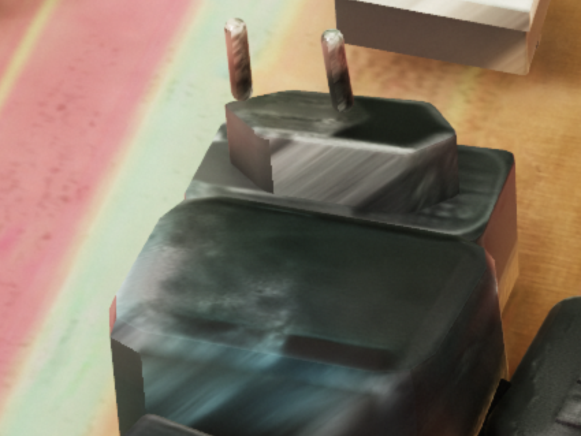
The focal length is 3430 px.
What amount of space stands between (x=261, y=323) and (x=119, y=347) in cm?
2.9

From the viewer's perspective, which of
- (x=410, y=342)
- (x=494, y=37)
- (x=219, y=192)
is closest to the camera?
(x=410, y=342)

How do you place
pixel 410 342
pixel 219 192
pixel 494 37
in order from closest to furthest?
pixel 410 342 < pixel 219 192 < pixel 494 37

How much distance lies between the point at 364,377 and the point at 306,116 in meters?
0.067

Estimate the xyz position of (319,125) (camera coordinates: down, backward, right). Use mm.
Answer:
(-19, -696, 6)

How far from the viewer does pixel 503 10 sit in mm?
751

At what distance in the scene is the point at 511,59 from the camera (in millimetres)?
763

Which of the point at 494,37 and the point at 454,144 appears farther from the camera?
the point at 494,37

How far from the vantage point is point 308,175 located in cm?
69.9

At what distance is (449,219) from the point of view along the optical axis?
696 millimetres

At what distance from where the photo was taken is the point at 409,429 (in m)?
0.662

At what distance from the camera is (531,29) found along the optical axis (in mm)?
761

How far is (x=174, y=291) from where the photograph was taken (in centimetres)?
67.3

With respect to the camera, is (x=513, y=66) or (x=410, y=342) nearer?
(x=410, y=342)

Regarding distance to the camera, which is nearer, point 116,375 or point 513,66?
point 116,375

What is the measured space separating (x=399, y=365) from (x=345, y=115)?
0.065 meters

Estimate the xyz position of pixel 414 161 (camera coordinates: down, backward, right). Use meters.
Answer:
(-0.011, -0.690, 0.025)

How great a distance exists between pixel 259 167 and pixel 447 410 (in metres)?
0.070

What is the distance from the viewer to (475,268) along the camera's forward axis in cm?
67.4

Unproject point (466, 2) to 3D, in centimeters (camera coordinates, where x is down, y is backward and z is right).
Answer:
(-4.7, -75.4, 3.9)

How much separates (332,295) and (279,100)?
0.053 meters

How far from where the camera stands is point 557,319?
70.6cm

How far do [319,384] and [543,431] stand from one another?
0.168 feet
